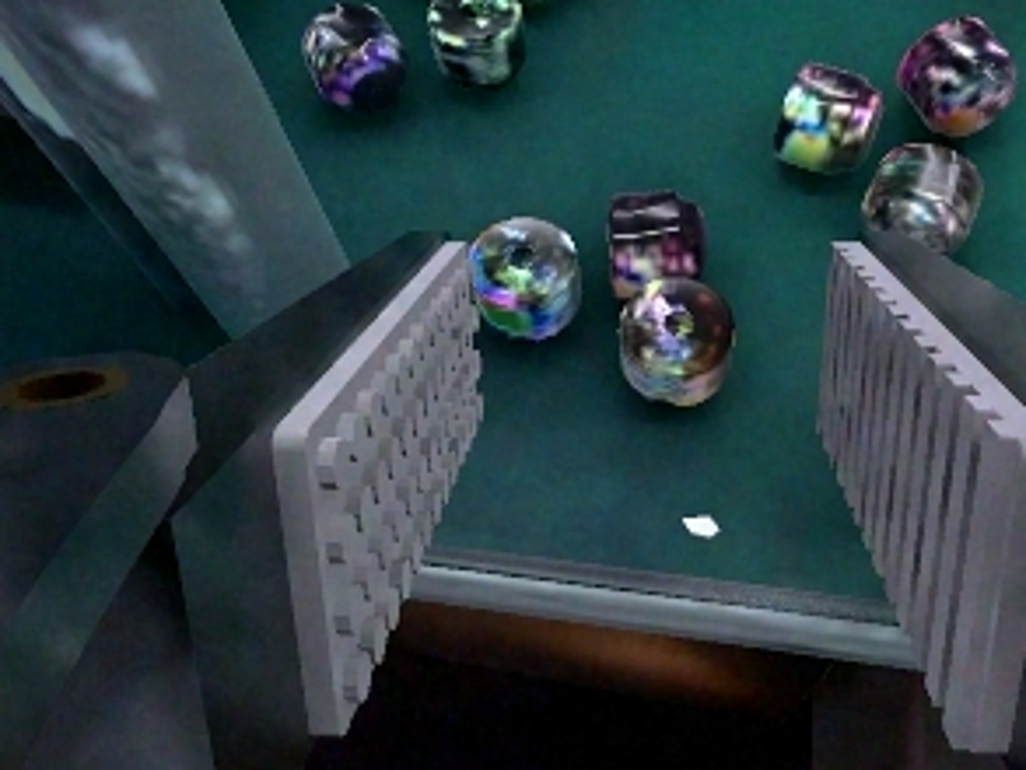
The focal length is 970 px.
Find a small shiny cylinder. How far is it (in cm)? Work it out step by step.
Pixel: (688, 337)
Edges: (677, 276), (677, 406)
Size in the image = 406 - 276 = 130 px
Actual size ~ 2.2 cm
Depth = focal length * actual size / size in the image = 970 * 2.2 / 130 = 16.4 cm
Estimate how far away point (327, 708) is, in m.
0.061
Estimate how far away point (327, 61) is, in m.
0.190
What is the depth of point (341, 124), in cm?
20.4
